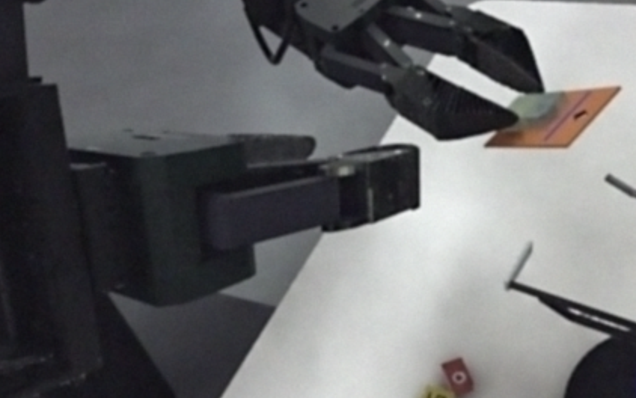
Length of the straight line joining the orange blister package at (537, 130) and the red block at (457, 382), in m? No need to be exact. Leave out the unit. 0.18
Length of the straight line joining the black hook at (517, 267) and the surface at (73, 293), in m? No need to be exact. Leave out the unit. 0.19
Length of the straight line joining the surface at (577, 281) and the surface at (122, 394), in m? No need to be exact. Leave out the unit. 0.70
